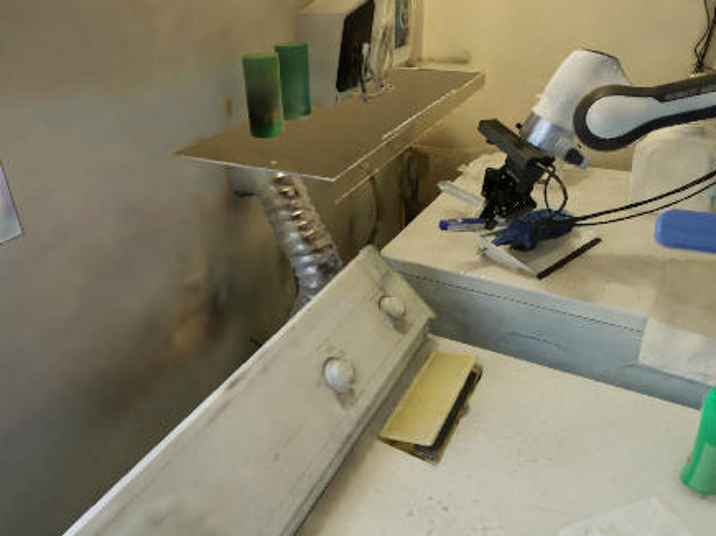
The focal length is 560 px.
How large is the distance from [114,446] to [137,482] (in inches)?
16.81

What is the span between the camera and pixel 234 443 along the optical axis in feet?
2.21

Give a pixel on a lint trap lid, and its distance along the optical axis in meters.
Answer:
(428,408), 0.872 meters

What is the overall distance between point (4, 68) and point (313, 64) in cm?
65.1

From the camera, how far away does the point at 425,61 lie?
1741 millimetres

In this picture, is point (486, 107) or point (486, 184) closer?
point (486, 184)

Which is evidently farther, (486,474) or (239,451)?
(486,474)

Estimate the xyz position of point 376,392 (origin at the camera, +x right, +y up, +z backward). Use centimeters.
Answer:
(2.5, -18.2, -85.2)

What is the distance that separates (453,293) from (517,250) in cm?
16.4

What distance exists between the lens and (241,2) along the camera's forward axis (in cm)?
99.5

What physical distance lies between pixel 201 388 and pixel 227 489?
1.763 feet

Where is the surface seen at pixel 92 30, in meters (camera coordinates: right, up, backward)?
(-0.371, 0.333, -0.733)

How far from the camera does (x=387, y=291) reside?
0.98 m

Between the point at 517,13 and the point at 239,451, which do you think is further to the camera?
the point at 517,13

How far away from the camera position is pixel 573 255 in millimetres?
1125

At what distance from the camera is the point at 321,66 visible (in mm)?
1151

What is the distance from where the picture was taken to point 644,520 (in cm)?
73.6

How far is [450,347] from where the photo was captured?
102.5 cm
